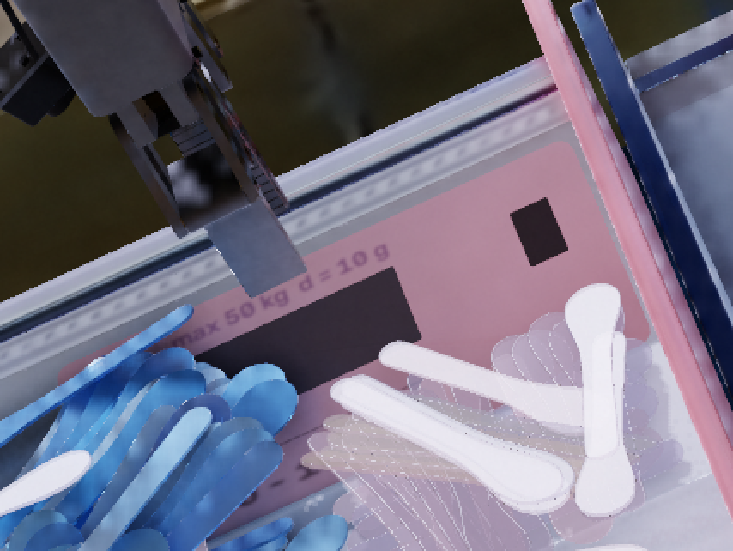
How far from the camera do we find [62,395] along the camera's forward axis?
70.78 inches

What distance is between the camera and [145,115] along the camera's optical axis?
1623 mm

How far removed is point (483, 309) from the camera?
5.857ft

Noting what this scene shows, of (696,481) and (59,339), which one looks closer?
(696,481)

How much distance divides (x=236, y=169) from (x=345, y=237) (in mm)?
190

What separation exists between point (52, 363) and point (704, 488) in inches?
11.40

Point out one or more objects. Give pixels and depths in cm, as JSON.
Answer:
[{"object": "pink end board", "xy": [593, 133], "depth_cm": 174.3}]

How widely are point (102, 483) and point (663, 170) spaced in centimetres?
24.7

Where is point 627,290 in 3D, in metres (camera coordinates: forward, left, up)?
(1.772, -0.099, -0.006)

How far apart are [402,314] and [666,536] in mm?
188

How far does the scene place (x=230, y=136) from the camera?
1647 millimetres

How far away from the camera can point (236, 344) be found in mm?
1809

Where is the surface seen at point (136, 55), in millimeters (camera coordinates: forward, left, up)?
(1594, 79, 75)

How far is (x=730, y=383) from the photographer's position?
1685 mm

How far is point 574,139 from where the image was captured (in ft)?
5.926

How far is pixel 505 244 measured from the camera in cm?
179.5
